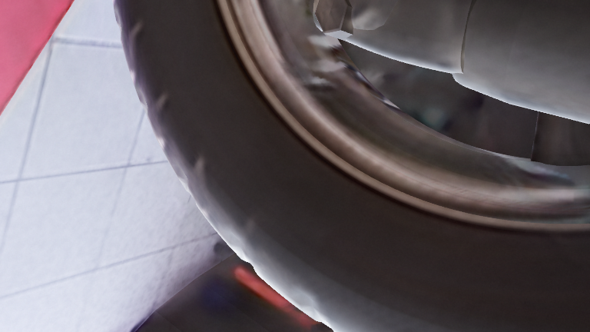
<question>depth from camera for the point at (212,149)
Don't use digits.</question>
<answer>two hundred seventy-five millimetres</answer>
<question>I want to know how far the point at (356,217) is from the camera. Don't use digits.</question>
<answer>two hundred fifty-one millimetres</answer>
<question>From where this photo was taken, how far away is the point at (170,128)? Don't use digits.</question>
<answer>two hundred eighty-seven millimetres</answer>
